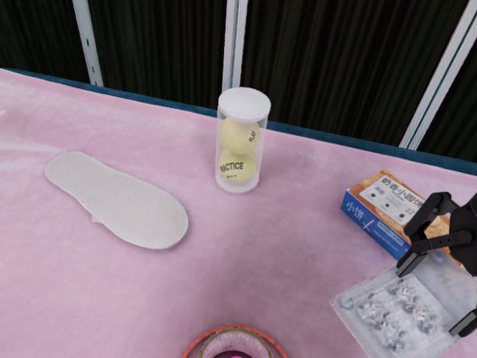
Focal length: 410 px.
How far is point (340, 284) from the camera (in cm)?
60.0
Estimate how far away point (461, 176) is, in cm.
77.8
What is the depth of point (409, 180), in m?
0.759
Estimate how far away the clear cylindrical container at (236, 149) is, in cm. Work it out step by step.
Real size ≈ 7.4 cm
Edge pixels: (216, 146), (262, 153)
Apparent size = sqrt((262 - 216)^2 + (153 - 146)^2) = 47 px
Depth = focal length * real size / apparent size = 410 * 7.4 / 47 = 64.6 cm
